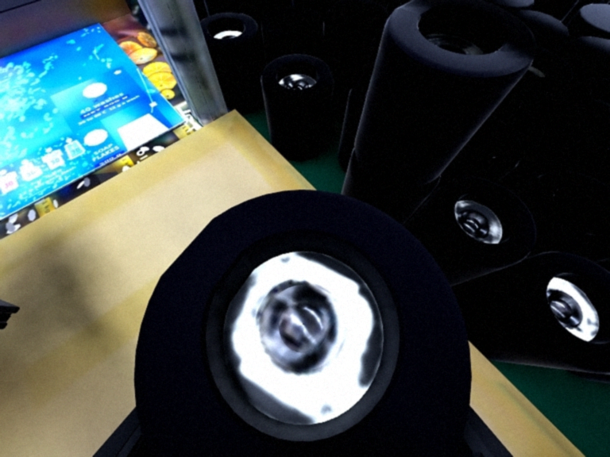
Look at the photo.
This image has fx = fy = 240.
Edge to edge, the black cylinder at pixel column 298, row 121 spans 3.3 inches.
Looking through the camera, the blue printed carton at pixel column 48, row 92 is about 14.9 inches away.
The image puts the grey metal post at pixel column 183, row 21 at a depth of 10.0 inches.
